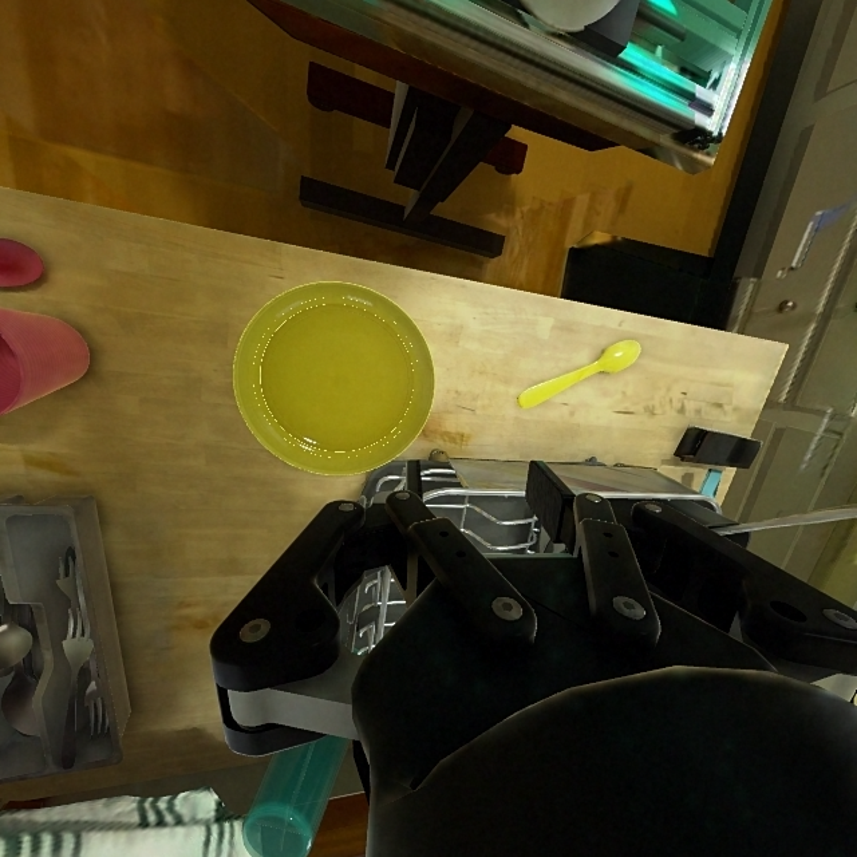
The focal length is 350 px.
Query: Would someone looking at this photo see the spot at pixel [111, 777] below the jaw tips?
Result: yes
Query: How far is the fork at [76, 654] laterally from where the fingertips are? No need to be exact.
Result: left: 14 inches
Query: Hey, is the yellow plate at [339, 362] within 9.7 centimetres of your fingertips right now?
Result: no
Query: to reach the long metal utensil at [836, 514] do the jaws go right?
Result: yes
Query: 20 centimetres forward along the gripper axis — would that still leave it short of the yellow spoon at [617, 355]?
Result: yes
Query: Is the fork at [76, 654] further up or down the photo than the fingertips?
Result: down
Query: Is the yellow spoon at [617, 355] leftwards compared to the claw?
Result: no
